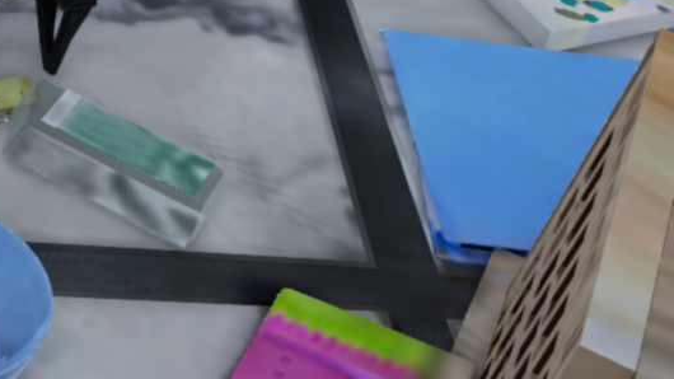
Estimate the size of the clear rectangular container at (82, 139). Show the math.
Actual size ≈ 15.1 cm
Edge pixels: (12, 112), (209, 211)
Size in pixels = √((209 - 12)² + (211 - 112)²) = 220 px
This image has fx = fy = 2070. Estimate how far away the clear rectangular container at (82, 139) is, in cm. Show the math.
Distance = focal length × actual size / size in pixels = 2070 × 15.1 / 220 = 142.1 cm
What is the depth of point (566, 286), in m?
1.23
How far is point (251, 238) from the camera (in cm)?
145.0
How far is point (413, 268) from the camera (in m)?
1.47
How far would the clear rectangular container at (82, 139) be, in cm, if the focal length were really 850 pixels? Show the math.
Distance = focal length × actual size / size in pixels = 850 × 15.1 / 220 = 58.3 cm
